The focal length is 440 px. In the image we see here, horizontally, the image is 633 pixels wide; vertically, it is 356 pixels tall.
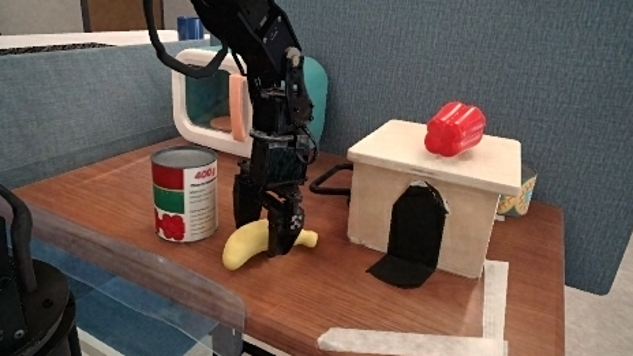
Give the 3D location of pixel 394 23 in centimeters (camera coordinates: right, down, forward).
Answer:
(10.9, -21.4, 61.2)

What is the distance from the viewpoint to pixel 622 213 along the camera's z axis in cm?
55.6

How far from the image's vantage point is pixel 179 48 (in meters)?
0.827

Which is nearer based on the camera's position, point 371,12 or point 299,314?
point 299,314

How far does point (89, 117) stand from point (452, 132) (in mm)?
525

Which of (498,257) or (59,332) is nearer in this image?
(59,332)

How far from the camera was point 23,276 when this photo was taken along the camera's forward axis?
8.61 inches

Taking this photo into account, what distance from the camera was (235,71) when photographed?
624 mm

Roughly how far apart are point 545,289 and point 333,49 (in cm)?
43.5

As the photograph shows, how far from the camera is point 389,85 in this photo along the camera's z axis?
643mm

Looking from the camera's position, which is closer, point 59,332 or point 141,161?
point 59,332

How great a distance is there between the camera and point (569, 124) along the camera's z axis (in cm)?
55.3

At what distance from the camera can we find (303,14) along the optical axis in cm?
67.0

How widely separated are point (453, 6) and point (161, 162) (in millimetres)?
416

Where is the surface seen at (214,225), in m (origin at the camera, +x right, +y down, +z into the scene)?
(-0.105, 0.049, 0.450)

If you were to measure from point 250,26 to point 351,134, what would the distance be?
15.65 inches

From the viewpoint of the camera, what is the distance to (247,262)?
0.409 meters
